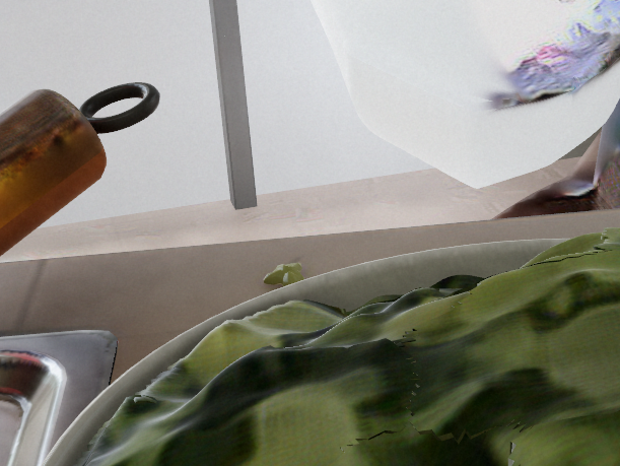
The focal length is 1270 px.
| straight-line distance the surface at (530, 402) to the chopped greens at pixel (479, 378) | 1.0 cm. |
| the surface at (530, 402) distance to camera | 15.3 cm. |
| distant one of the chopped greens at pixel (479, 378), the surface at (294, 226) | The surface at (294, 226). |
| measured depth of the surface at (68, 238) | 218.2 cm. |
| deeper object, the surface at (453, 244) vs the surface at (270, 293) | The surface at (453, 244). |
| the surface at (476, 235) camera range | 43.0 cm. |
